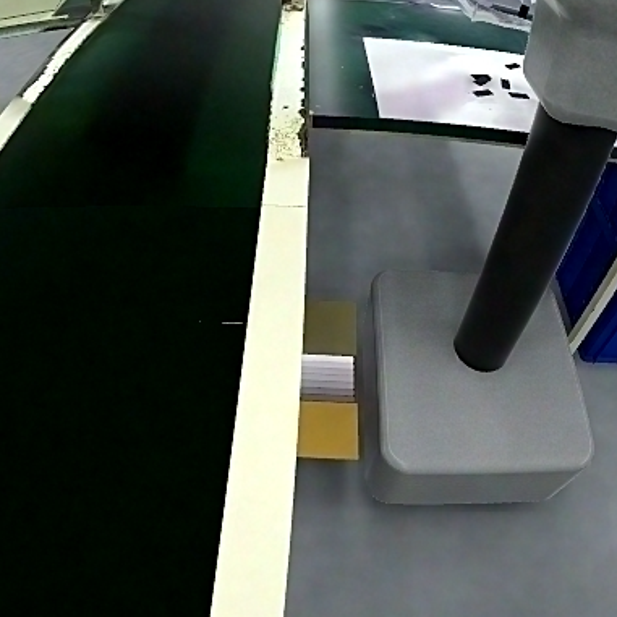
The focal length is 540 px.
**Question:** What depth does the camera see the cream side rail at [290, 76] at?
**Answer:** 35.9 inches

**Question:** Does the dark green conveyor belt at [199, 136] sit beyond the 20 inches mark from the camera? (yes/no)
**Answer:** yes

**Question:** Q: distance between the cream side rail at [290, 76] and the dark green conveyor belt at [199, 136]?
**Answer:** 9.4 inches

**Question:** How far is the white sheet at [426, 88] to the spot at [457, 410]?
**Answer:** 24.4 inches

**Question:** Check which of the spot at [73, 595] and the white sheet at [426, 88] is farther from the camera.
**Answer:** the white sheet at [426, 88]

**Question:** Who's farther from the camera here, the spot at [347, 308] or the spot at [269, 38]?
**Answer:** the spot at [347, 308]

**Question:** In this picture, how far from the camera is the spot at [457, 410]?
**Answer:** 41.4 inches

